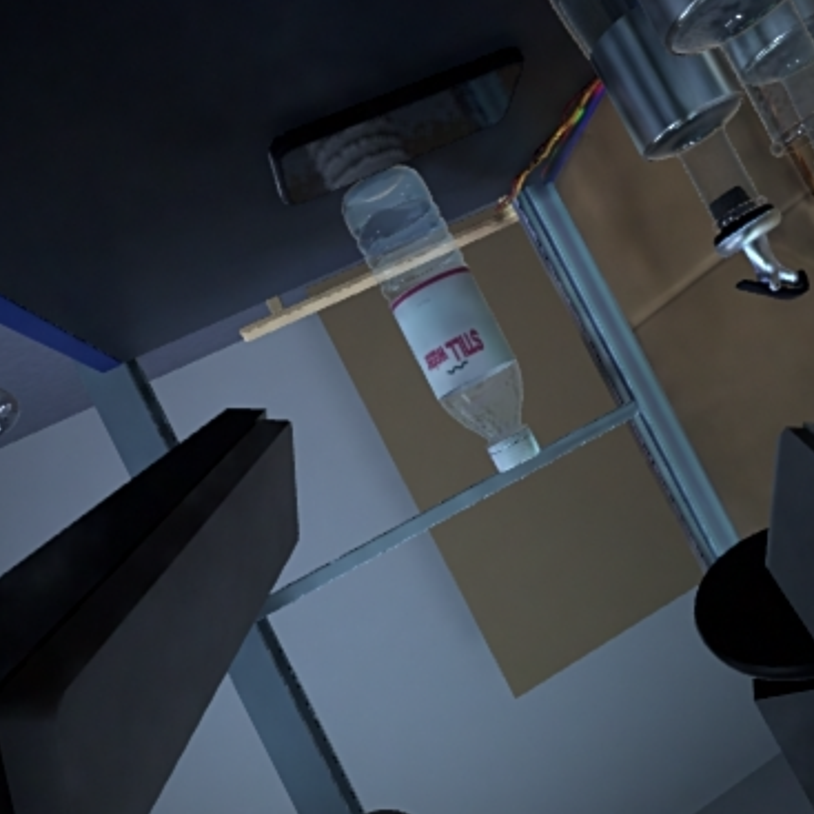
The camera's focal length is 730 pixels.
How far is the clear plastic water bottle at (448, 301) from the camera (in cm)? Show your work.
Physical span: about 5.9 cm
Opposite edges: (401, 326), (478, 286)
Apparent span = sqrt((478 - 401)^2 + (326 - 286)^2) = 87 px
Depth = focal length * physical span / apparent span = 730 * 5.9 / 87 = 49.5 cm
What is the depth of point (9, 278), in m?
0.390
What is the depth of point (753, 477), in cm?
62.0
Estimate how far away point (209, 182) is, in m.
0.399
